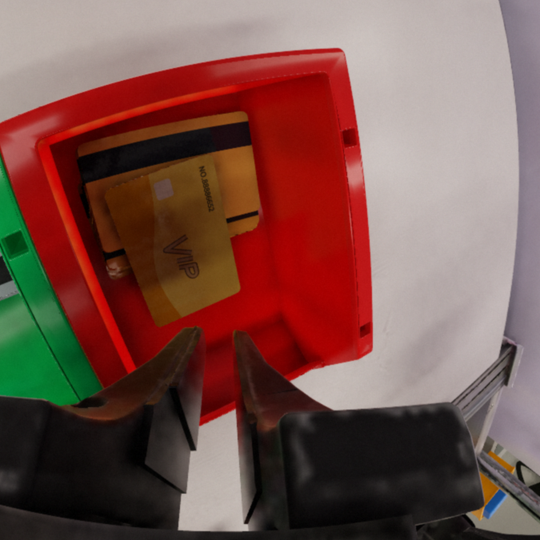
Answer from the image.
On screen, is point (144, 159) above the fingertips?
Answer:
Yes.
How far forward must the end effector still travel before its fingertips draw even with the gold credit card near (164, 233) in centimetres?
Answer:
5.6 cm.
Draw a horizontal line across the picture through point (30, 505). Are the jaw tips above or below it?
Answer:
Above.
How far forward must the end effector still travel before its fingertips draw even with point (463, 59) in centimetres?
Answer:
22.4 cm.
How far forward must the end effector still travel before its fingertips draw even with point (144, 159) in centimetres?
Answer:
7.2 cm.
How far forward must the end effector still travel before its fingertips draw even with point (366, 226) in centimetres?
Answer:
3.4 cm.
